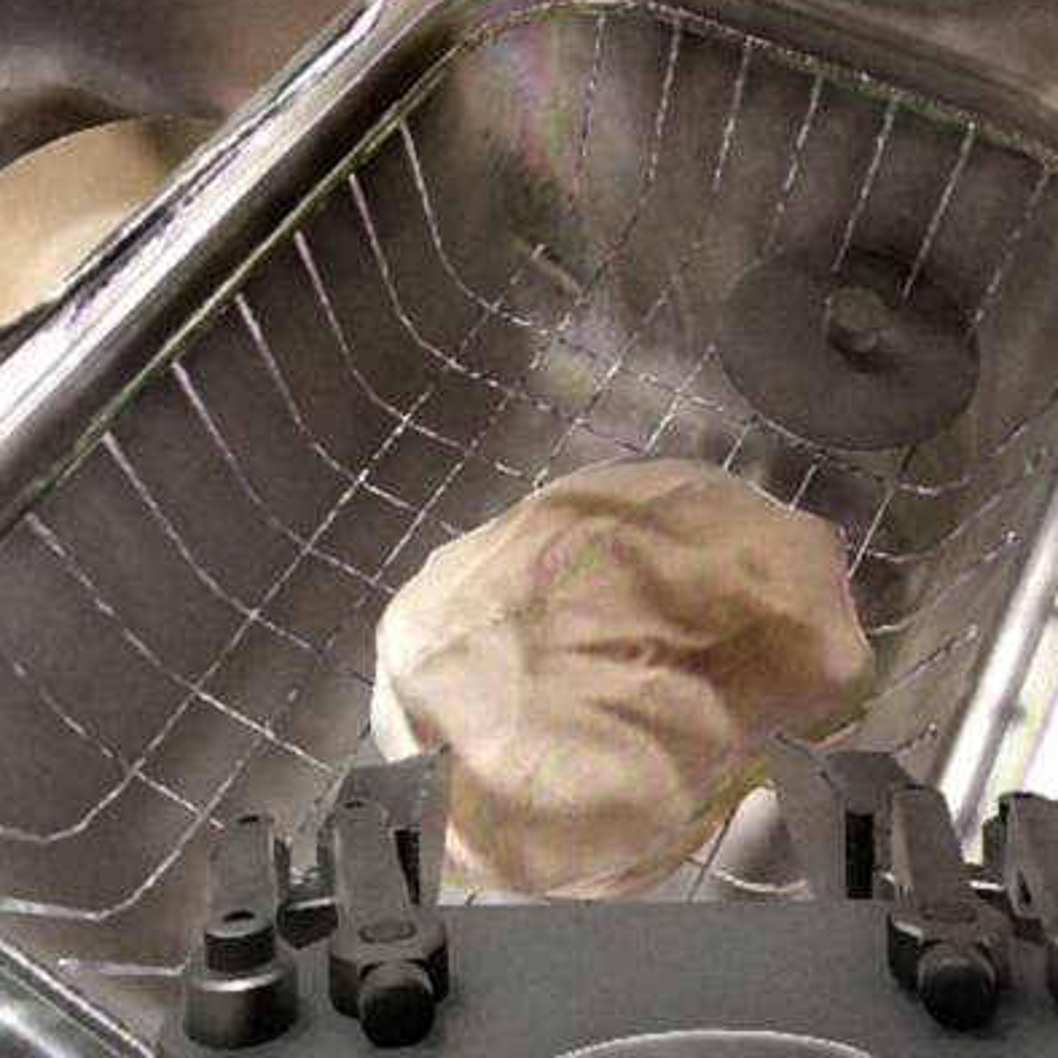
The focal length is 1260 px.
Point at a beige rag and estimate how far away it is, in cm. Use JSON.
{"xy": [549, 640], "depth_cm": 29.5}
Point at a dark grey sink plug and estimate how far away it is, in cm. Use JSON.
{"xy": [828, 374], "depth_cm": 35.7}
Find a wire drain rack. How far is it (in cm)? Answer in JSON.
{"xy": [159, 361], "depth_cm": 28.4}
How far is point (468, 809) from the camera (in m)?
0.27
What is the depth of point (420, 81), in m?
0.34
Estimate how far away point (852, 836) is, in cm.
16.8
